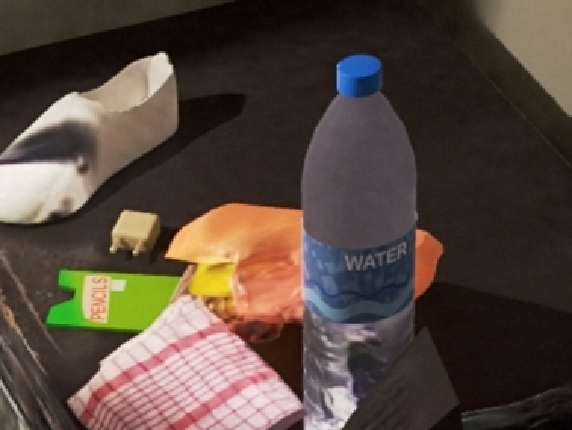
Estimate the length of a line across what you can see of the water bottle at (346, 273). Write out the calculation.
Physical span ≈ 7.9 cm
Endpoints: (301, 273), (414, 273)
Span in pixels = 414 - 301 = 113 px
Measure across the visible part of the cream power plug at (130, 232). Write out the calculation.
Physical span ≈ 3.5 cm
Endpoints: (113, 230), (157, 236)
Span in pixels = sqrt((157 - 113)^2 + (236 - 230)^2) = 44 px
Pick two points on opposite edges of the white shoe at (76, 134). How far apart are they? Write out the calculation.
Physical span ≈ 7.5 cm
Endpoints: (53, 104), (110, 176)
Span in pixels = sqrt((110 - 53)^2 + (176 - 104)^2) = 92 px
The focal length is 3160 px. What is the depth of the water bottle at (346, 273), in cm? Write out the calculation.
Depth = focal length * physical span / span in pixels = 3160 * 7.9 / 113 = 220.9 cm
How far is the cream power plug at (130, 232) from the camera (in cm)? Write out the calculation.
Depth = focal length * physical span / span in pixels = 3160 * 3.5 / 44 = 251.4 cm
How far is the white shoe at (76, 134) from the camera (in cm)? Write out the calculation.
Depth = focal length * physical span / span in pixels = 3160 * 7.5 / 92 = 257.6 cm
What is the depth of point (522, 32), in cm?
280.4
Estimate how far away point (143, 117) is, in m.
2.620
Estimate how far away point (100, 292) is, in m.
2.476
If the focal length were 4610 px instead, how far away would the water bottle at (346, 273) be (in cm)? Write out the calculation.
Depth = focal length * physical span / span in pixels = 4610 * 7.9 / 113 = 322.3 cm
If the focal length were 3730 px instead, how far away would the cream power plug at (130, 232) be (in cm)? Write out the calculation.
Depth = focal length * physical span / span in pixels = 3730 * 3.5 / 44 = 296.7 cm
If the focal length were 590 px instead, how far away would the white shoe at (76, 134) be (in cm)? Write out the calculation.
Depth = focal length * physical span / span in pixels = 590 * 7.5 / 92 = 48.1 cm
